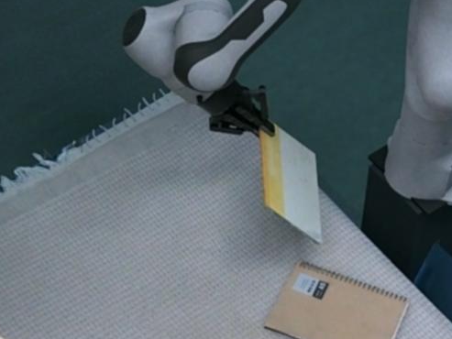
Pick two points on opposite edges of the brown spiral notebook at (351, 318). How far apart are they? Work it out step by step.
Physical size ≈ 21.3 cm
Endpoints: (281, 292), (396, 335)
Size in the image = √((396 - 281)² + (335 - 292)²) = 123 px
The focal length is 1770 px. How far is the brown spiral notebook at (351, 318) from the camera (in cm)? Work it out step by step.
Depth = focal length × physical size / size in the image = 1770 × 21.3 / 123 = 306.5 cm
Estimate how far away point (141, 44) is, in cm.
284.5
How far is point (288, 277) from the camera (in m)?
3.102
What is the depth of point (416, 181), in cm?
319.4
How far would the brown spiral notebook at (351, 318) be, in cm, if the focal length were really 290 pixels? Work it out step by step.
Depth = focal length × physical size / size in the image = 290 × 21.3 / 123 = 50.2 cm
